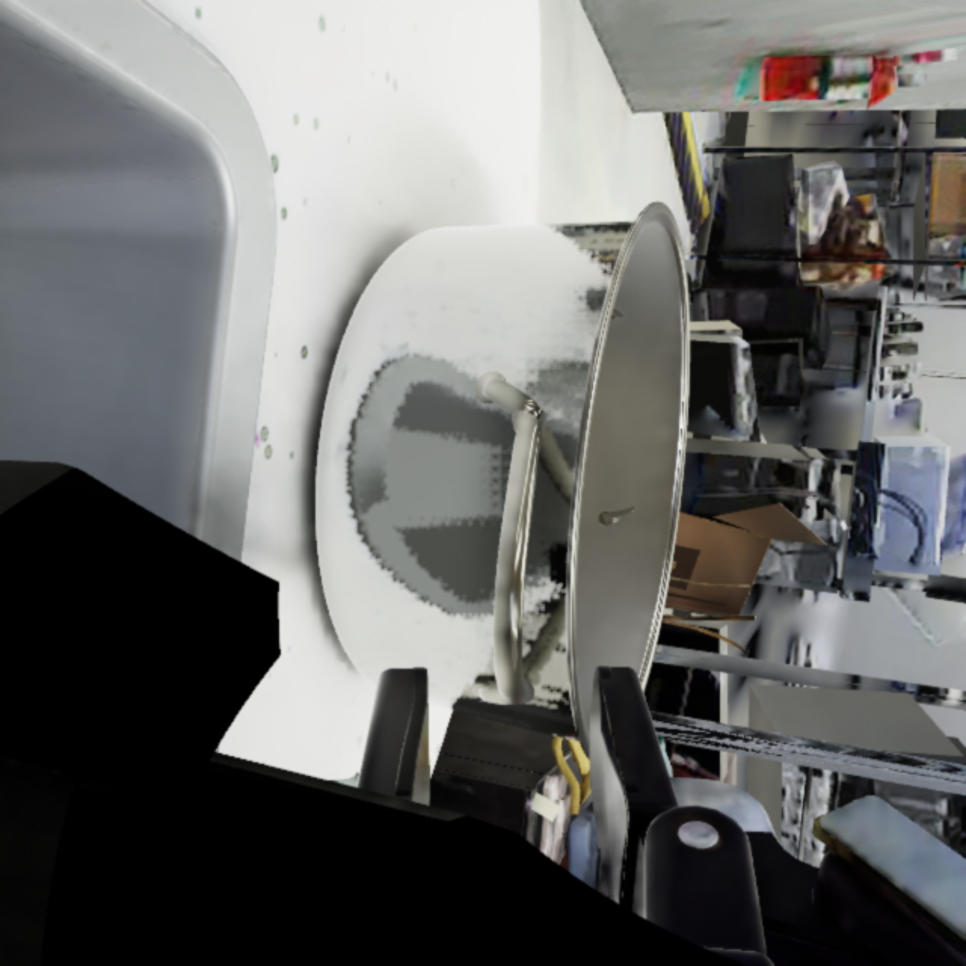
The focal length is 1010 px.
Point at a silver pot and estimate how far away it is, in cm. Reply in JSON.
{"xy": [449, 512], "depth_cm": 19.3}
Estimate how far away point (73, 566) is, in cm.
1.9
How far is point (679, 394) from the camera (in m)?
0.291
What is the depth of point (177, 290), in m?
0.175
